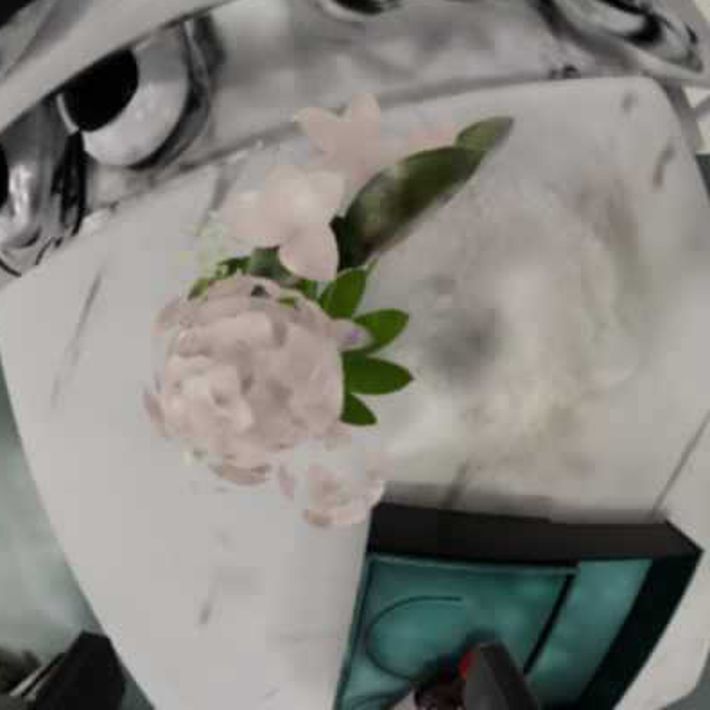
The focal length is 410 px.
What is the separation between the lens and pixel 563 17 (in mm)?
622

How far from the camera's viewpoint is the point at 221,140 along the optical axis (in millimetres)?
729

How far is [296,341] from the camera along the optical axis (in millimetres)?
114

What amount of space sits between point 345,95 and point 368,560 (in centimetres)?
79.6

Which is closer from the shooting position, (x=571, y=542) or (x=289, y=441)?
(x=289, y=441)

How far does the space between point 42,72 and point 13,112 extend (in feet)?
0.278

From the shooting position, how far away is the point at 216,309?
4.72 inches

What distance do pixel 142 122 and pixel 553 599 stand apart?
823 millimetres

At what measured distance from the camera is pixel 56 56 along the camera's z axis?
340 millimetres

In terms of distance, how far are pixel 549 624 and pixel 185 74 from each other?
2.882 feet

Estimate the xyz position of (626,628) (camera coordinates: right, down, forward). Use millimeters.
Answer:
(262, 251, 261)

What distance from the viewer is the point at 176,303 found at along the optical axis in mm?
134

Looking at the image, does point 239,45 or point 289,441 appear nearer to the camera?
point 289,441

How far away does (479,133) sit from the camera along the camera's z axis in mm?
186

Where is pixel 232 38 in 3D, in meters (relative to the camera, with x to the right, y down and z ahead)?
(-0.264, -0.733, 0.707)

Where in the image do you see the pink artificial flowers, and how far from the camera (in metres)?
[230,370], 0.105 metres

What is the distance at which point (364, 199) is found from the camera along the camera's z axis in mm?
146

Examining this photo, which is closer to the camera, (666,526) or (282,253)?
(282,253)
